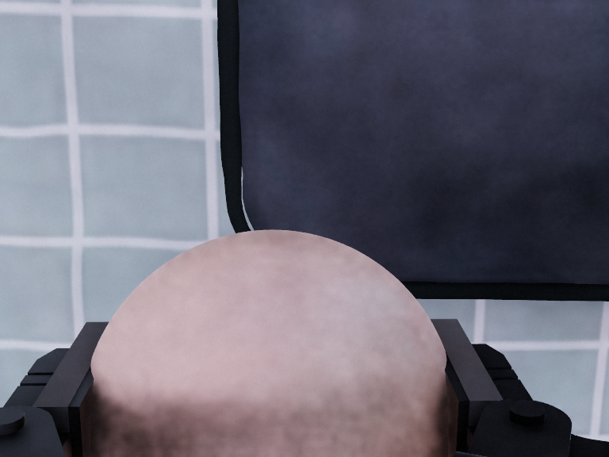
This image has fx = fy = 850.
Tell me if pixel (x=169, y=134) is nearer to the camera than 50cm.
Yes.
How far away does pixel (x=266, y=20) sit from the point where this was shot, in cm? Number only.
26.9
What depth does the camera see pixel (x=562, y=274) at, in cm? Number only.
29.5
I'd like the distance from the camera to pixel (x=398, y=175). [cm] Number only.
28.4
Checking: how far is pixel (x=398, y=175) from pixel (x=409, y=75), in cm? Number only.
3.3
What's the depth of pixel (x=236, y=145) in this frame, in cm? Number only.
27.9
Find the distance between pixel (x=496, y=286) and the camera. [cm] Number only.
29.5
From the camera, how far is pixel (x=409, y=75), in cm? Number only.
27.5
